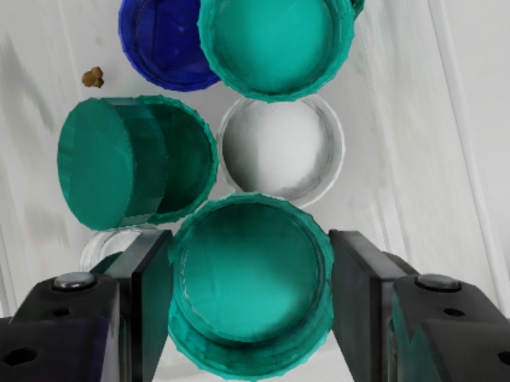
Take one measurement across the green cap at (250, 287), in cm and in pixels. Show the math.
True span ~ 3.7 cm
Opposite edges: (174, 287), (329, 287)
Span in the image = 329 - 174 = 155 px
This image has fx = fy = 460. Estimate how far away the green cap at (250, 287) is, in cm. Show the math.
Depth = focal length * true span / span in the image = 460 * 3.7 / 155 = 11.0 cm
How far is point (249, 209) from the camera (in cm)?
11.1
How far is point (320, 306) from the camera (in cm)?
10.9
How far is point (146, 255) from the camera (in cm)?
8.3
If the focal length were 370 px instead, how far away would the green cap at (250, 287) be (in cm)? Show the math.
Depth = focal length * true span / span in the image = 370 * 3.7 / 155 = 8.8 cm
